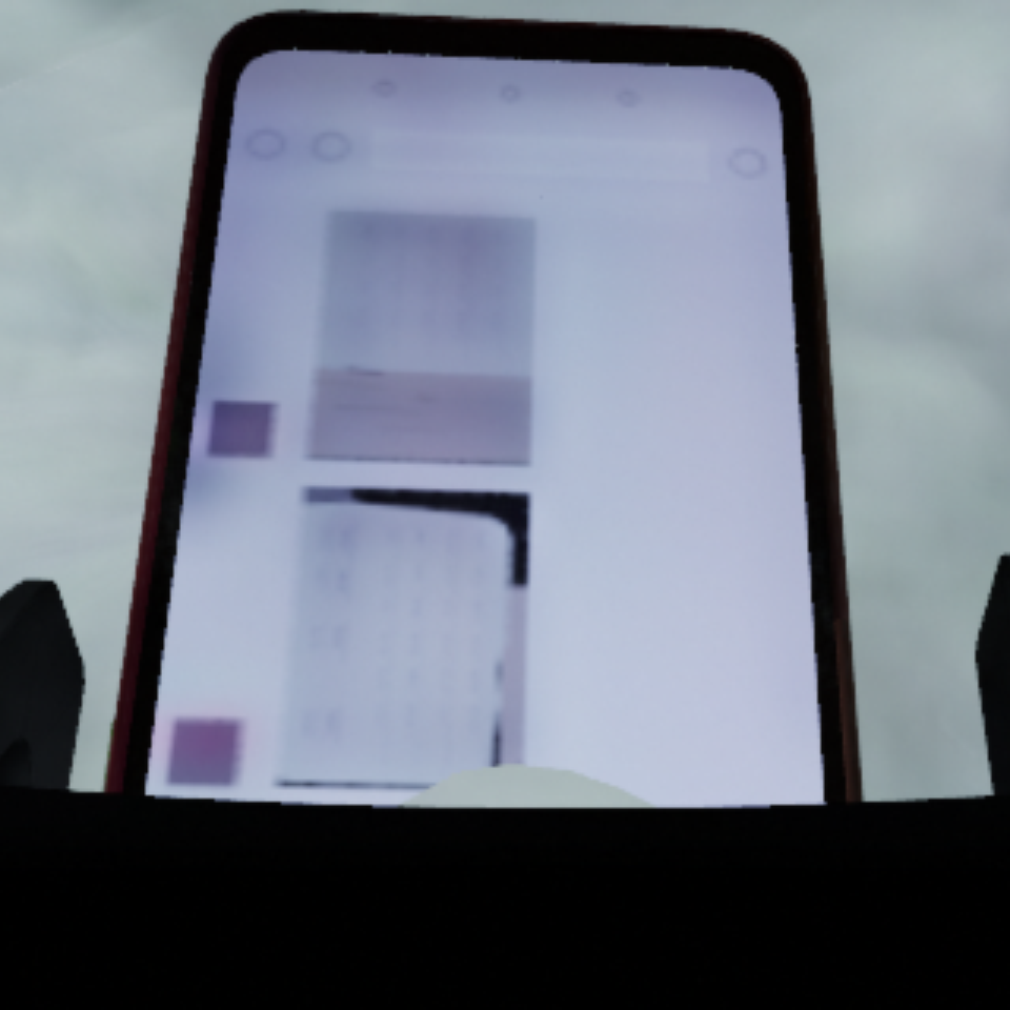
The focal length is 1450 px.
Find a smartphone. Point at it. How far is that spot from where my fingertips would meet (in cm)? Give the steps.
Where the fingertips would meet: pixel (526, 611), depth ≈ 14.0 cm
Smartphone: pixel (459, 288), depth ≈ 17.5 cm
Forward = object depth − fingertip depth = 17.5 − 14.0 = 3.5 cm
Right of the fingertips ≈ -0.9 cm
Down from the fingertips ≈ -3.6 cm
Straight-line distance = √(forward² + right² + down²) = √(3.5² + (-0.9)² + (-3.6)²) = 5.1 cm
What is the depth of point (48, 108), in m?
0.185
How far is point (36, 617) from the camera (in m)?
0.131
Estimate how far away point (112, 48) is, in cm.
19.6
